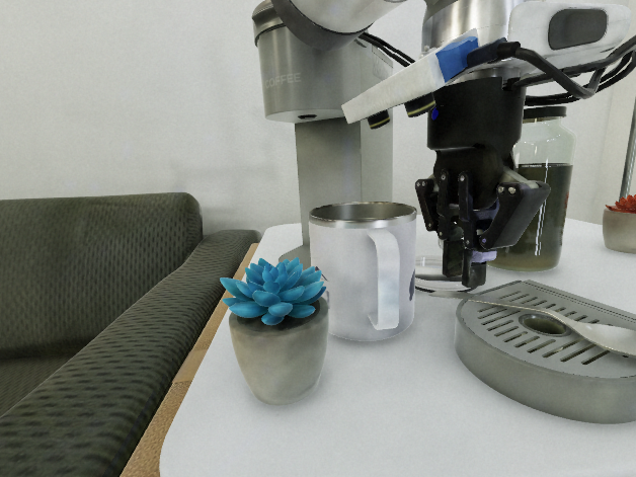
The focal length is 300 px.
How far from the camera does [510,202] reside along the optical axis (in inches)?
8.55

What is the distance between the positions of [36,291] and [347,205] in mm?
732

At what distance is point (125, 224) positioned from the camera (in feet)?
2.235

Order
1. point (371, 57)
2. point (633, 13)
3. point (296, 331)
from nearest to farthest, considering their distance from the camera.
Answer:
point (296, 331) → point (371, 57) → point (633, 13)

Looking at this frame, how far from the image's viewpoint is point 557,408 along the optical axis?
0.157 meters

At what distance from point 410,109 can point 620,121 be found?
104.1cm

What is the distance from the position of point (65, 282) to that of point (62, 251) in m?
0.068

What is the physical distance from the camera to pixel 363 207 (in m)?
0.288

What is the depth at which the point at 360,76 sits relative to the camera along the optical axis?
38.6 centimetres

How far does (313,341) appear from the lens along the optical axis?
0.543 ft

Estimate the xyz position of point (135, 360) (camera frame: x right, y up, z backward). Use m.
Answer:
(-0.195, -0.130, -0.318)

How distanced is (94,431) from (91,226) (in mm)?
573

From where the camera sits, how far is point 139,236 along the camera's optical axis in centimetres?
67.7

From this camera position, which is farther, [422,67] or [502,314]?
[502,314]

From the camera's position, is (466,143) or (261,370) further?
(466,143)

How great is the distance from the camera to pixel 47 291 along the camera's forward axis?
639 millimetres

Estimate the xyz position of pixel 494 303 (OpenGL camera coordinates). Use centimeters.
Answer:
(13.1, -4.8, -22.0)
